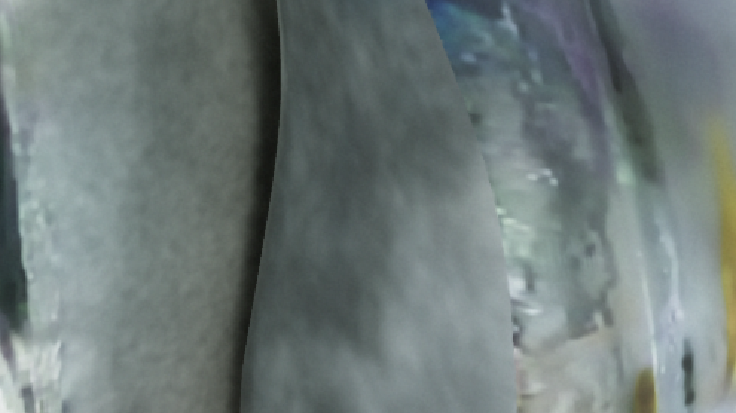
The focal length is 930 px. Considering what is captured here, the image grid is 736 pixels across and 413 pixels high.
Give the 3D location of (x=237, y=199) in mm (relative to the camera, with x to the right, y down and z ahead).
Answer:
(-44, -2, 312)

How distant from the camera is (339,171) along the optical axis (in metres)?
0.268

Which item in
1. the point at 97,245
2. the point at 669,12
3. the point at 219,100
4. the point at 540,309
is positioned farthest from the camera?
the point at 219,100

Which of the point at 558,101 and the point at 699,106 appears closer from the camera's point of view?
the point at 558,101

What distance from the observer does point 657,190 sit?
0.244 m

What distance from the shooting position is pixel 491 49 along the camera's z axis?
228mm

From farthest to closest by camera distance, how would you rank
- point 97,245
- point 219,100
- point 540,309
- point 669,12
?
point 219,100
point 97,245
point 669,12
point 540,309

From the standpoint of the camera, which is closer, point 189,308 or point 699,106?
point 699,106

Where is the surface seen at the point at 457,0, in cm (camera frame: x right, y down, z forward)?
(2.1, -4.9, 22.6)

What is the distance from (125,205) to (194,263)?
0.036m

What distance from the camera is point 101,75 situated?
26.2cm

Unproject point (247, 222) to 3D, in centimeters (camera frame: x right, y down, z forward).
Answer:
(-4.2, 0.5, 31.9)

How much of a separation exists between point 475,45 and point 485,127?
0.065 ft

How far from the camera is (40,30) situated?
24.4cm

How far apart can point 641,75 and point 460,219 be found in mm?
60

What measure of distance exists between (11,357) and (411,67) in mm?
141

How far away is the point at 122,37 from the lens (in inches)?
10.39

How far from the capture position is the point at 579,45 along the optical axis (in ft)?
0.774

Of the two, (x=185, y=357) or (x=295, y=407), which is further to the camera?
(x=185, y=357)

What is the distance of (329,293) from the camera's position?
27.6 centimetres

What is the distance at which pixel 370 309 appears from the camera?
0.262 metres

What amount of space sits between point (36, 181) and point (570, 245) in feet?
0.475

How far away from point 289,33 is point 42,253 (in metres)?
0.097
